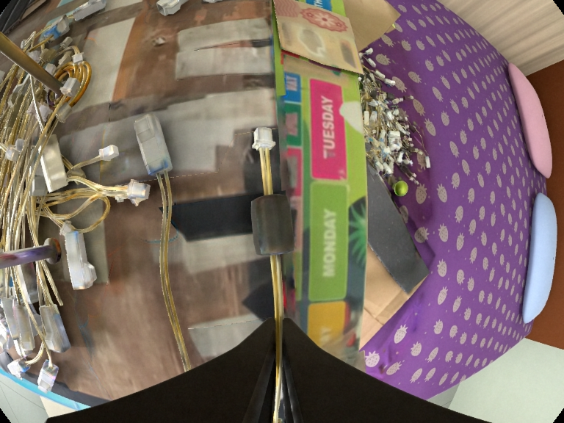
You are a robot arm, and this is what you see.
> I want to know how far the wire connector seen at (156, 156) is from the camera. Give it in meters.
Roughly 0.085 m from the viewpoint.
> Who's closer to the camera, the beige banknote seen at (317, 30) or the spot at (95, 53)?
I'd say the spot at (95, 53).
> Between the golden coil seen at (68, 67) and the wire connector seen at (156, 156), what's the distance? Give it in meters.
Somewhere around 0.097 m.
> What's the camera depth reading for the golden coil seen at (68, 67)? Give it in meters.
The camera is 0.079 m from the golden coil seen at (68, 67).
